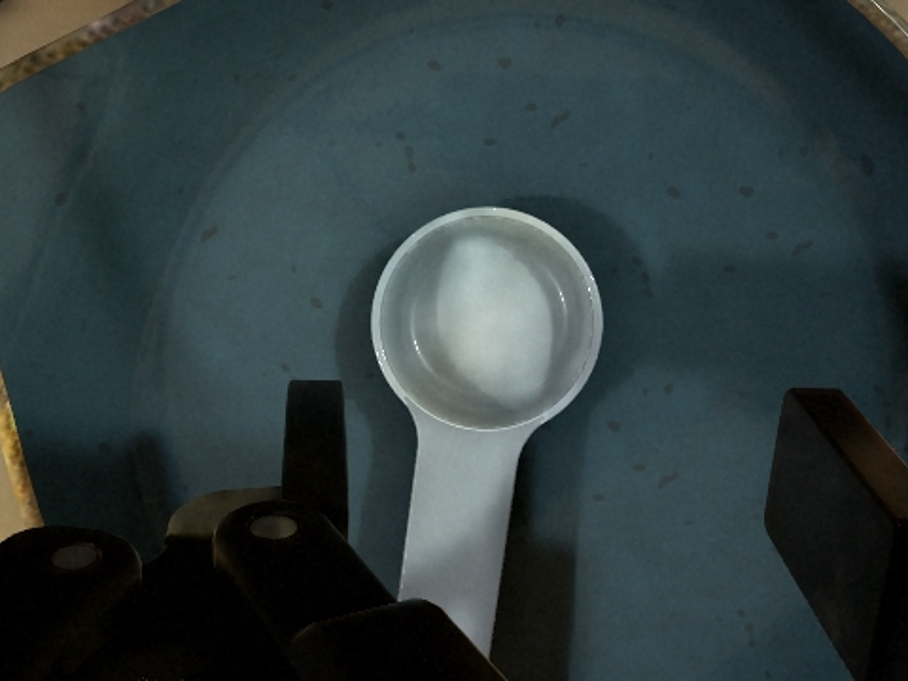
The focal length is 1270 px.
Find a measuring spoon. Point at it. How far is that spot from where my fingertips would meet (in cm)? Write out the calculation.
Where the fingertips would meet: pixel (554, 438), depth ≈ 17.3 cm
Measuring spoon: pixel (479, 358), depth ≈ 24.4 cm
Forward = object depth − fingertip depth = 24.4 − 17.3 = 7.1 cm
Right of the fingertips ≈ -0.4 cm
Down from the fingertips ≈ -1.0 cm
Distance = √(forward² + right² + down²) = √(7.1² + (-0.4)² + (-1.0)²) = 7.2 cm
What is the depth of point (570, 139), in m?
0.240
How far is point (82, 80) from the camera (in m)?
0.217
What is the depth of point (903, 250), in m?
0.230
